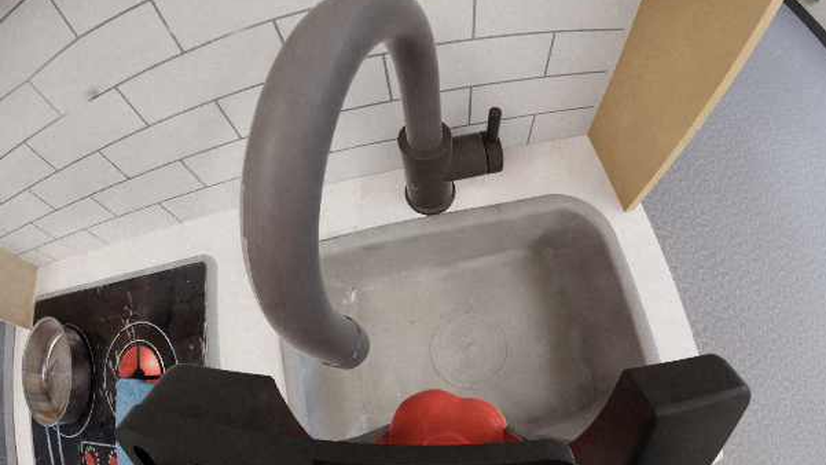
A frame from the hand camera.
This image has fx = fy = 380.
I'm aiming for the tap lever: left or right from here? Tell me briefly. The tap lever? right.
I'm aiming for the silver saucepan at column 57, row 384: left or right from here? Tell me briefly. The silver saucepan? left.
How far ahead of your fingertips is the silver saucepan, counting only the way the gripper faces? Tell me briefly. Roughly 37 millimetres.
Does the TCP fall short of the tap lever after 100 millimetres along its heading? yes
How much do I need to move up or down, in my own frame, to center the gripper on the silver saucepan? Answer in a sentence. Shift 78 millimetres down to line up.
